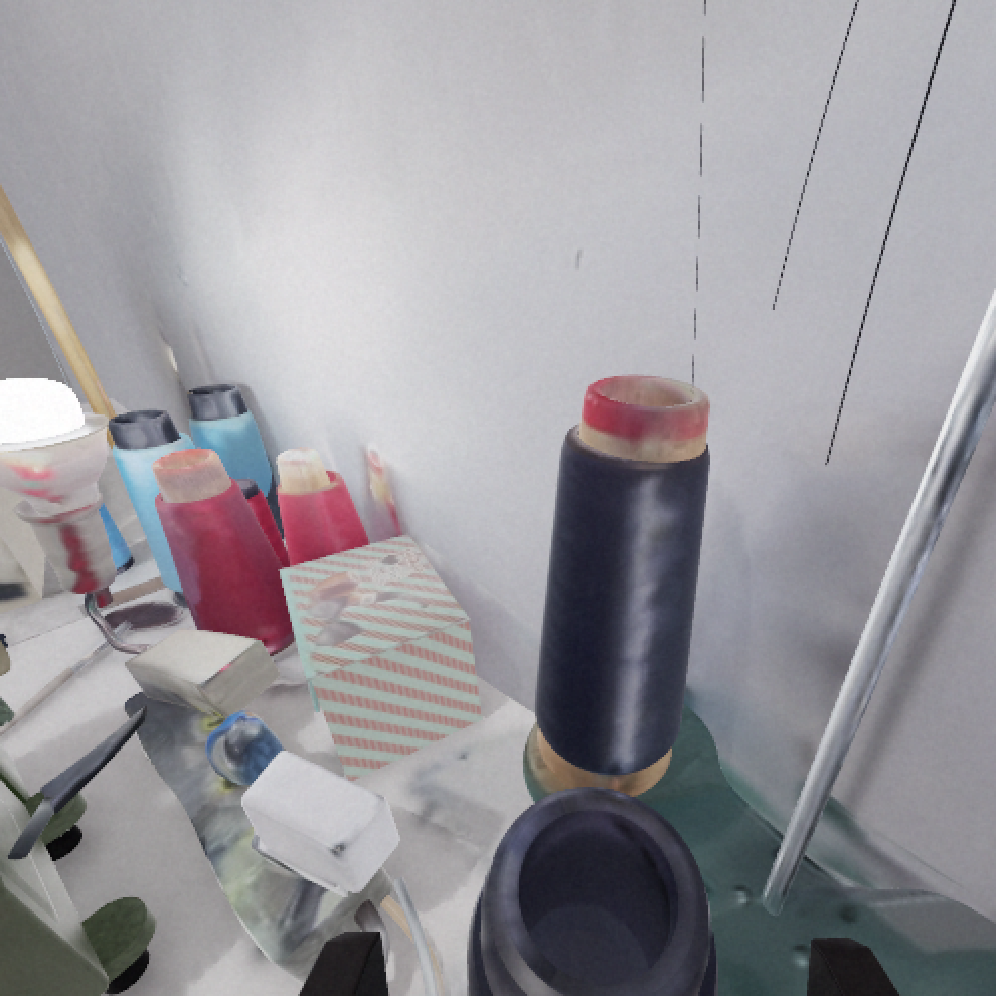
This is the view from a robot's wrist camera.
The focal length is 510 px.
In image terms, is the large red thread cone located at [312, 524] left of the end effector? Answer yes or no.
yes
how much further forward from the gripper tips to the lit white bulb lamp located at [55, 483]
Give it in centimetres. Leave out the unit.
23.2
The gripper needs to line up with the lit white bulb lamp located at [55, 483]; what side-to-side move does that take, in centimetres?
left: 30.6
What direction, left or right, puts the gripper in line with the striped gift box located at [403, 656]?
left
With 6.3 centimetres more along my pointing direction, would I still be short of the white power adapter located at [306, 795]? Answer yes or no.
yes
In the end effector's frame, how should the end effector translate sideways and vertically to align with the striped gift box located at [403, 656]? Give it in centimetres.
left: 10.6 and down: 4.9
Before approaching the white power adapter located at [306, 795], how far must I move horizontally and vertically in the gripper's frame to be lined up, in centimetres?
left: 12.2 and down: 7.2
